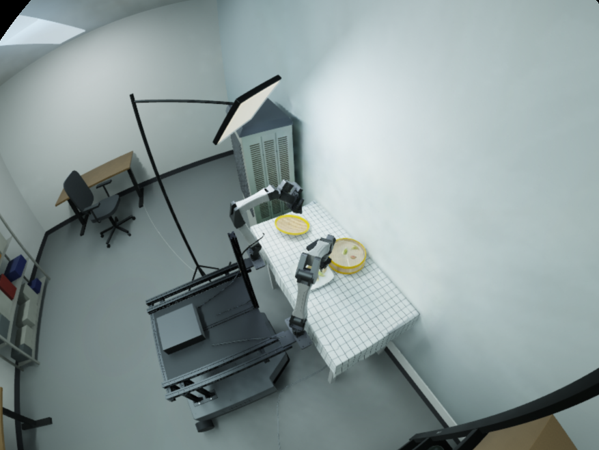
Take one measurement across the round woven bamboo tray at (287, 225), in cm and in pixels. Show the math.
Physical size ≈ 26.0 cm
Edge pixels: (274, 225), (309, 225)
Size in the image = 309 - 274 = 35 px
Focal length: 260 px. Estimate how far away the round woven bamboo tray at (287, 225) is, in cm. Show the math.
Depth = focal length * physical size / size in the image = 260 * 26.0 / 35 = 193.1 cm
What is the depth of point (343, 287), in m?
1.568
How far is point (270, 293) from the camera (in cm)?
241.4
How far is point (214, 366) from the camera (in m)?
1.205
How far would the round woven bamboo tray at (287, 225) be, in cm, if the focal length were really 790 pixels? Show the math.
Depth = focal length * physical size / size in the image = 790 * 26.0 / 35 = 586.9 cm
